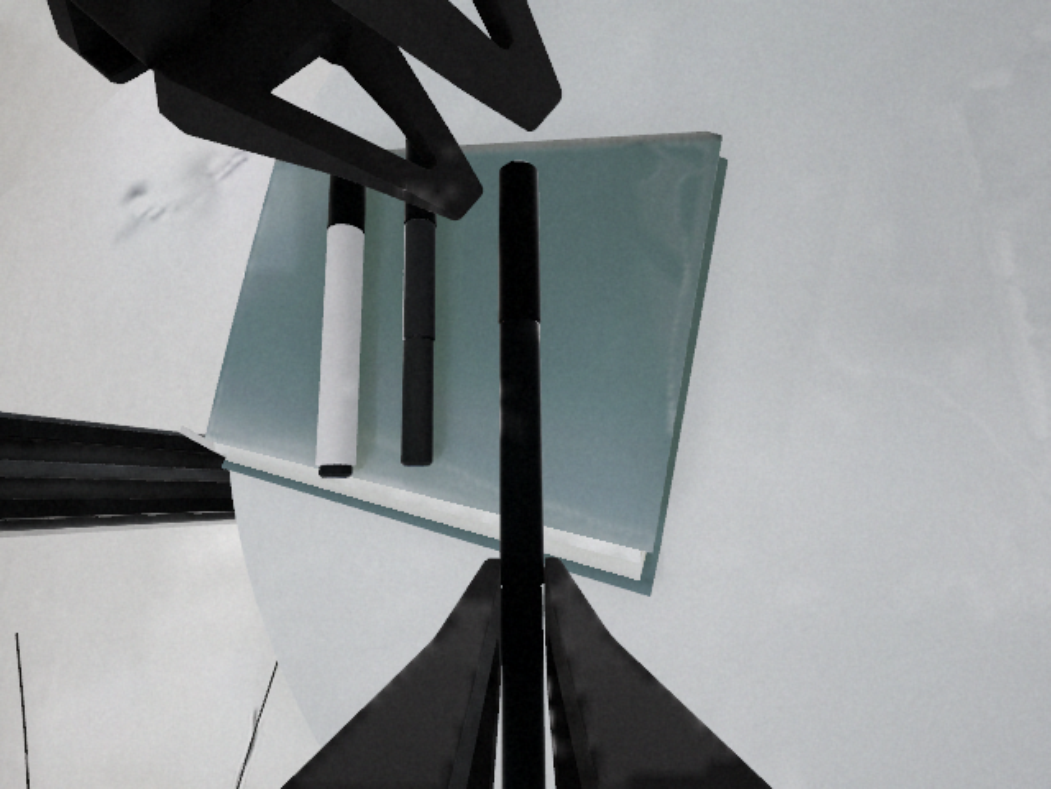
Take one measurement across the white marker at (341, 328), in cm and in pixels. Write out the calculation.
Actual span ≈ 10.5 cm
Edges: (335, 478), (346, 225)
Span in pixels = √((346 − 335)² + (478 − 225)²) = 253 px
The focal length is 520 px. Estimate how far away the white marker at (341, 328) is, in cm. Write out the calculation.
Depth = focal length × actual span ÷ span in pixels = 520 × 10.5 ÷ 253 = 21.6 cm
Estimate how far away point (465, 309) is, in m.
0.204
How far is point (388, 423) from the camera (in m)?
0.209
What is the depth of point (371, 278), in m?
0.225
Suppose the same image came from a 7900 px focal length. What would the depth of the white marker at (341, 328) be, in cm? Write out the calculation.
Depth = focal length × actual span ÷ span in pixels = 7900 × 10.5 ÷ 253 = 327.9 cm
